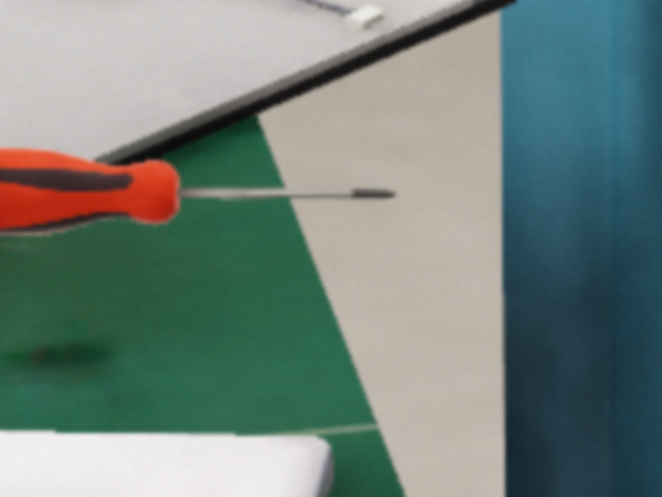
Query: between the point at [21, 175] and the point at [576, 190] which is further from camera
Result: the point at [576, 190]
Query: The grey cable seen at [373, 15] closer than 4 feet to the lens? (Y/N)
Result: N
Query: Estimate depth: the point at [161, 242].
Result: 5.6 feet
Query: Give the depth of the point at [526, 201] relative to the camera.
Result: 6.9 feet
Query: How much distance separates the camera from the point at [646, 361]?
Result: 6.7 feet
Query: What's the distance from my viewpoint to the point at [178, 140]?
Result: 5.8 feet
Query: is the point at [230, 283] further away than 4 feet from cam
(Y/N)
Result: Y
